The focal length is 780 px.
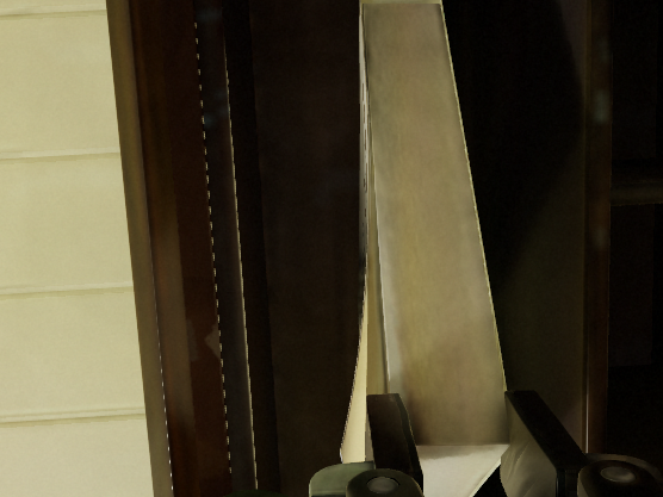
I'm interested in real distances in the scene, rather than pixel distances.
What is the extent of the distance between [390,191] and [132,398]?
0.359m

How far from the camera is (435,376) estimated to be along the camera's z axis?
0.164 metres

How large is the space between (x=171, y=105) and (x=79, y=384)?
0.347 metres

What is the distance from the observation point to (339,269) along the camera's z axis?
455 mm

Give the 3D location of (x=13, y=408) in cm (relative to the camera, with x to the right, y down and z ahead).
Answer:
(-20.4, 10.3, 49.6)

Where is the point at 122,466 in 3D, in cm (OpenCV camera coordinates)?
(-13.7, 14.3, 50.3)

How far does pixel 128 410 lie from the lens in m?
0.499

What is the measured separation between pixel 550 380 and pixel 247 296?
121mm

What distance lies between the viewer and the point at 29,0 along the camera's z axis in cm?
46.9

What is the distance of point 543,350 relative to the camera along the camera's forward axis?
0.249 m

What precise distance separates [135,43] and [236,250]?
56 millimetres

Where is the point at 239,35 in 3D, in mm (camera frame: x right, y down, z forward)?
(-41, -93, 348)

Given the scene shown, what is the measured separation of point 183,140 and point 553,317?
4.80 inches

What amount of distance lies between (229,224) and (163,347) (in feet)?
0.117

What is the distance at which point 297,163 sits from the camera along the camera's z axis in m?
0.447

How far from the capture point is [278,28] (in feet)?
1.437

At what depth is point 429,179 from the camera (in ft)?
0.619

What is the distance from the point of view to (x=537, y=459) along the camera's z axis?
0.138 meters
